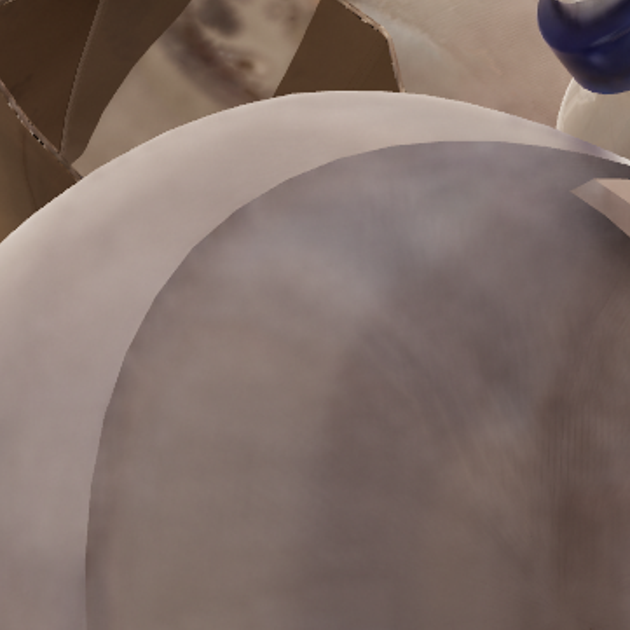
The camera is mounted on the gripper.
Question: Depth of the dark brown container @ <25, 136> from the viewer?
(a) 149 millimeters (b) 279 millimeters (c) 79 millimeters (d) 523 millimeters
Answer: b

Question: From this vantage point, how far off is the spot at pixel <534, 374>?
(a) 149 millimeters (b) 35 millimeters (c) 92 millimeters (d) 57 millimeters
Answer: c

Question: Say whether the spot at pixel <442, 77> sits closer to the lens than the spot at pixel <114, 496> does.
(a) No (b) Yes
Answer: a

